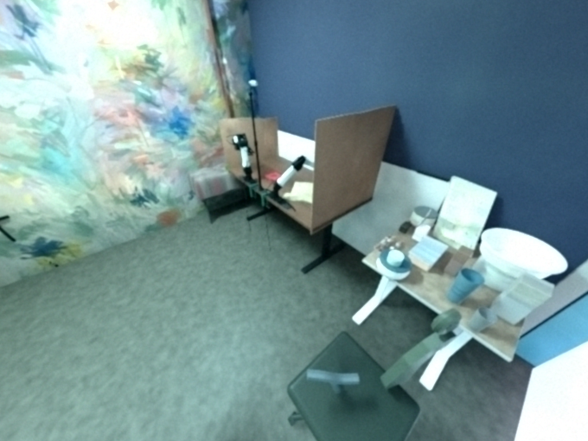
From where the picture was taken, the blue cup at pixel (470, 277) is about 1.01 metres away.
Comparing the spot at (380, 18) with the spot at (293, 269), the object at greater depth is the spot at (293, 269).
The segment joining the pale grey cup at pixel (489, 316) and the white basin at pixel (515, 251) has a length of 0.53 metres.
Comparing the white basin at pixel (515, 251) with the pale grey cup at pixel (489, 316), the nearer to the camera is the pale grey cup.
